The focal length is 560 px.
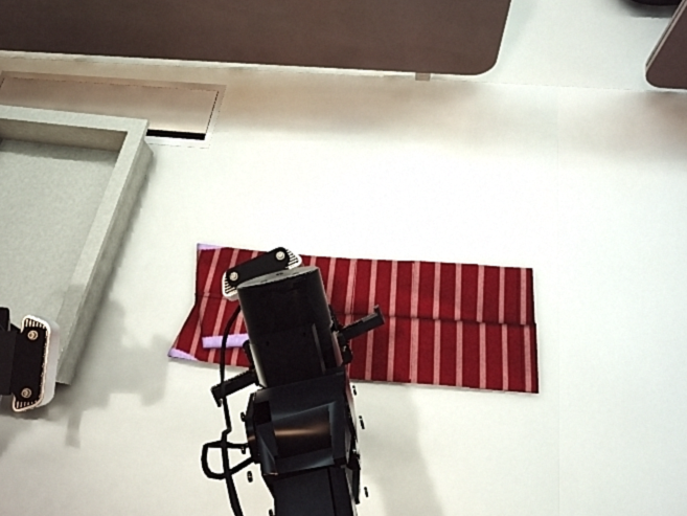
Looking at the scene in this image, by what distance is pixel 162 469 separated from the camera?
651mm

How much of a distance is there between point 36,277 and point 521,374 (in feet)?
2.114

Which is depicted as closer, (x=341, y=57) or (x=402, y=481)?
(x=402, y=481)

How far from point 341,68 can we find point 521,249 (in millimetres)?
373

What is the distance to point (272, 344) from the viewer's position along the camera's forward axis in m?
0.373

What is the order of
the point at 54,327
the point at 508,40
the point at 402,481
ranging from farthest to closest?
the point at 508,40 > the point at 402,481 > the point at 54,327

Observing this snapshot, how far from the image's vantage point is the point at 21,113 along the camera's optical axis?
0.792m

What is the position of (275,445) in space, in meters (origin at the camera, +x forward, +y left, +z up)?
(0.310, 0.038, -0.104)

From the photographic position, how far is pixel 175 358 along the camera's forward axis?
0.700 metres

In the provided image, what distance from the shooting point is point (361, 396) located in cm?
66.3

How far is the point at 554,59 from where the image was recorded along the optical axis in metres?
0.826

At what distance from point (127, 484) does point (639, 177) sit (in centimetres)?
74.9

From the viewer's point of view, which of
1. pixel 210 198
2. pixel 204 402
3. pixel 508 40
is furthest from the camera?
pixel 508 40

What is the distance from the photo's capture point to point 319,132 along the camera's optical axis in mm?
813

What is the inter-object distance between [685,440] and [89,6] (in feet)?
3.068

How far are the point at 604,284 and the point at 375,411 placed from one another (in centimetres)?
32.3

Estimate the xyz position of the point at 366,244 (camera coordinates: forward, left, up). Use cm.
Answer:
(73.8, -3.0, 1.8)

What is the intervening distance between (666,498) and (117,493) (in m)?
0.607

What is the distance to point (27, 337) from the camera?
0.441 m

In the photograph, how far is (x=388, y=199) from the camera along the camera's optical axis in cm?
76.1

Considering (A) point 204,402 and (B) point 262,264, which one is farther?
(A) point 204,402

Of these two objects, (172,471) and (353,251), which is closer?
(172,471)

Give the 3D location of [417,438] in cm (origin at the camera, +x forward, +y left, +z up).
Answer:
(64.0, -8.5, -20.6)
